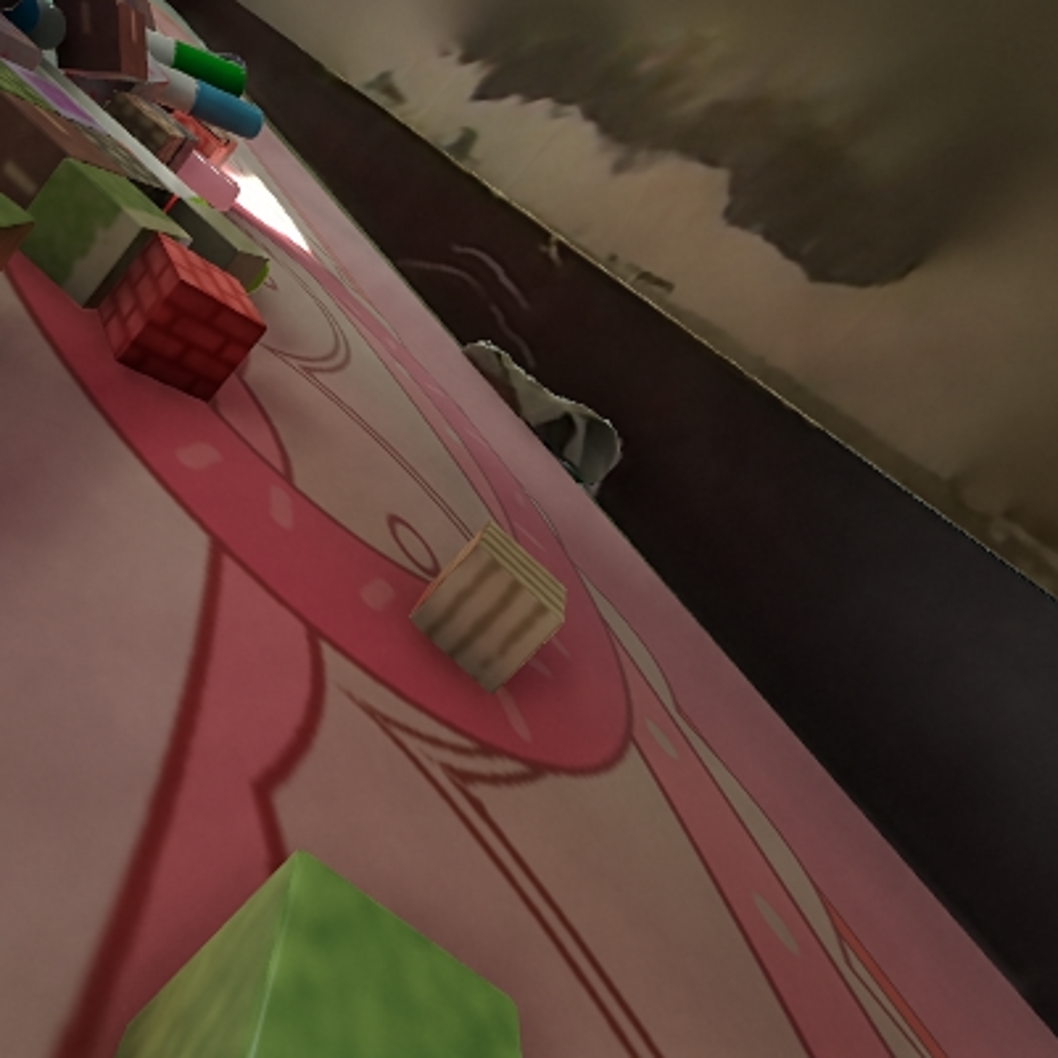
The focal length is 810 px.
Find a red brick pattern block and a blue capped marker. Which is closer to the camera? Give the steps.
Red brick pattern block: at (175, 302), depth ≈ 14.0 cm
Blue capped marker: at (201, 96), depth ≈ 31.1 cm
Comparison: 14.0 < 31.1
Closer to the camera: red brick pattern block
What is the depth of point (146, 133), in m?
0.251
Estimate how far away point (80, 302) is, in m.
0.149
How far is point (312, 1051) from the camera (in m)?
0.043
